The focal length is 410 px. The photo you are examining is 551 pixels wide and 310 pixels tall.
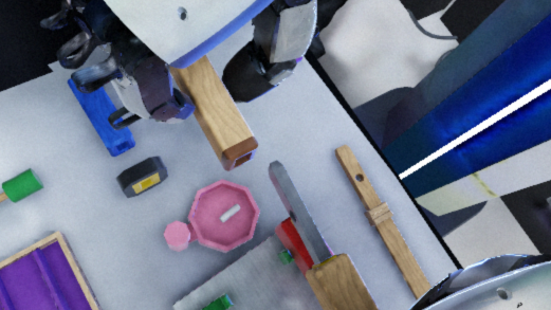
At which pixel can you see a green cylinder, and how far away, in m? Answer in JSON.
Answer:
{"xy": [31, 180], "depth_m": 0.319}

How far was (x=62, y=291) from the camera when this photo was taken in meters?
0.310

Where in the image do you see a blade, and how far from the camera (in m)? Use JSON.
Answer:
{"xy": [294, 205], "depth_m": 0.238}

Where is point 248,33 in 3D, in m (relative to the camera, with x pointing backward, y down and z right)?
(-0.422, -0.129, -0.029)

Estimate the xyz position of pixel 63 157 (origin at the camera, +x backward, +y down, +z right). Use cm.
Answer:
(-34.7, 0.2, -18.3)

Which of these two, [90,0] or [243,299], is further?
[243,299]

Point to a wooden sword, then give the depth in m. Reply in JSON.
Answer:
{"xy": [385, 230], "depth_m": 0.372}

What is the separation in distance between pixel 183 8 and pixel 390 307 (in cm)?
31.1

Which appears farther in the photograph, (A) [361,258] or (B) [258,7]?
(A) [361,258]

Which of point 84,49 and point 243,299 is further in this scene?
point 243,299

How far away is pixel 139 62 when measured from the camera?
0.165 m

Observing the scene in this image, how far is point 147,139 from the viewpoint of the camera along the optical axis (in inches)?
14.40

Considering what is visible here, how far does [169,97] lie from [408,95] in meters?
0.799

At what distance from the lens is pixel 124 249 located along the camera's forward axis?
33.3 centimetres

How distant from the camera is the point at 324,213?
1.231 ft

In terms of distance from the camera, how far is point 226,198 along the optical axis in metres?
0.358

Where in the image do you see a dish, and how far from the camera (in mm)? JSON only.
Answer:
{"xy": [219, 197], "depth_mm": 357}

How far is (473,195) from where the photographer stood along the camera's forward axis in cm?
81.1

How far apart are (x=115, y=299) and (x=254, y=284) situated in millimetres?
109

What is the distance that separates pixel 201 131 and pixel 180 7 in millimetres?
234

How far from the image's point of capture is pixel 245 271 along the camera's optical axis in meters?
0.323
